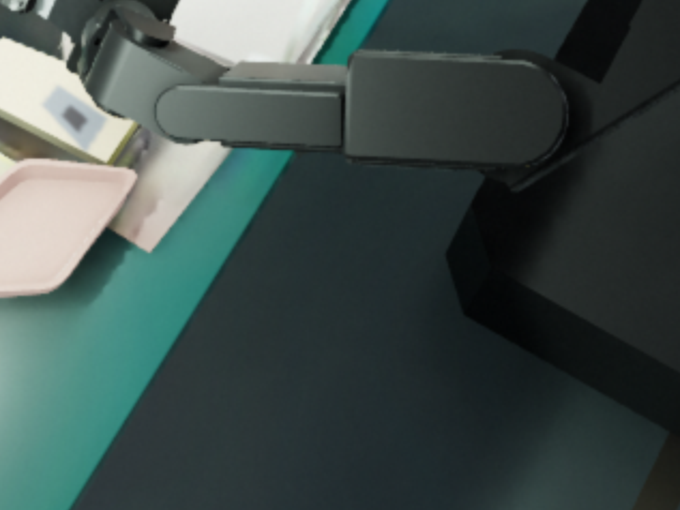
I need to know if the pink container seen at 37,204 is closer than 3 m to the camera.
yes
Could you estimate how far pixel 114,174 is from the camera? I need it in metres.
1.56 m
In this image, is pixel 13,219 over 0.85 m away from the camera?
yes
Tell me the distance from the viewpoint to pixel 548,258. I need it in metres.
2.16 m
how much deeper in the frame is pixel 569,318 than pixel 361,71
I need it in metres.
0.85 m
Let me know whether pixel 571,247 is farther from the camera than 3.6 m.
no
